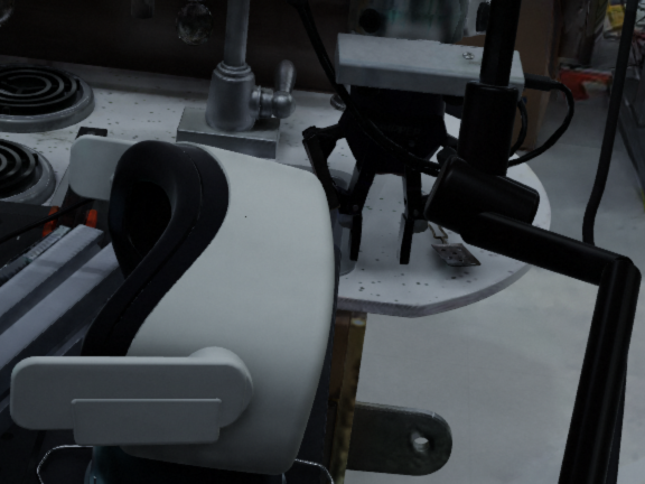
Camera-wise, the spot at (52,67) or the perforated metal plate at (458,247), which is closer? The perforated metal plate at (458,247).
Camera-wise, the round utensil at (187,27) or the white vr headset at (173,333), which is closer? The white vr headset.
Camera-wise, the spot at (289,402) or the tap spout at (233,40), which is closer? The spot at (289,402).
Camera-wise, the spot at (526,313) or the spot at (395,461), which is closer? The spot at (395,461).
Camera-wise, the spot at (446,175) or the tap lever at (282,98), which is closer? The spot at (446,175).
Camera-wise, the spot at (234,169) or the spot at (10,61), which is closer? The spot at (234,169).
